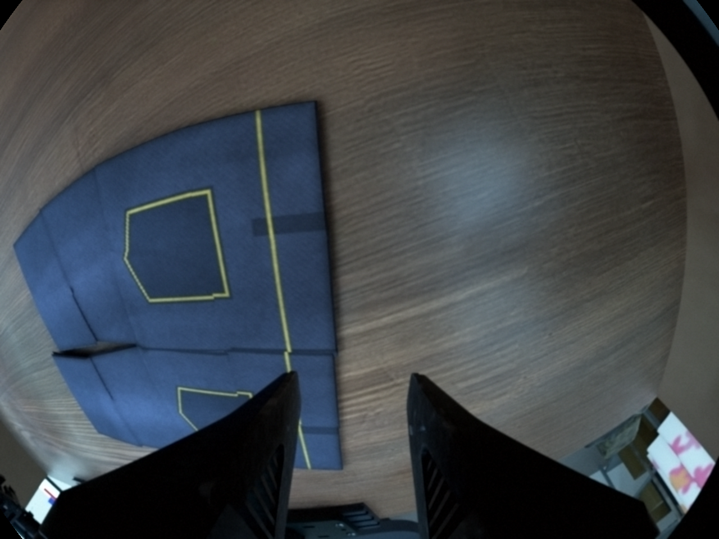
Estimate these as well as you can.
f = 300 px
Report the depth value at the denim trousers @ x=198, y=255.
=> 15.5 cm
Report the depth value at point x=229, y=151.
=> 13.5 cm
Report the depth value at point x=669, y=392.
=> 19.8 cm
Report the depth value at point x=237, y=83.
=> 12.7 cm
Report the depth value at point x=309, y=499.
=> 25.8 cm
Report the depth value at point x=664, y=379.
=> 20.9 cm
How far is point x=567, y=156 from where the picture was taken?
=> 13.9 cm
